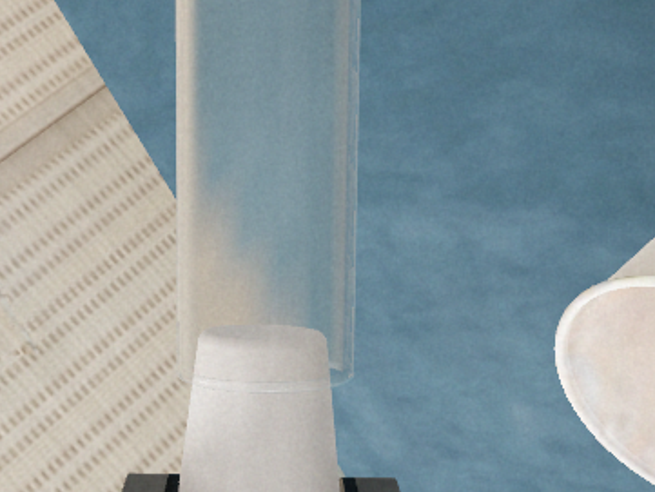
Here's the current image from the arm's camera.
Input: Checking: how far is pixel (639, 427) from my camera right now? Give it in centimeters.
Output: Around 34.9 cm.
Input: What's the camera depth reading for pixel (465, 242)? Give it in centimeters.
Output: Around 47.2 cm.
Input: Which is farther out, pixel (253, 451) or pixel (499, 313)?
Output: Pixel (499, 313).
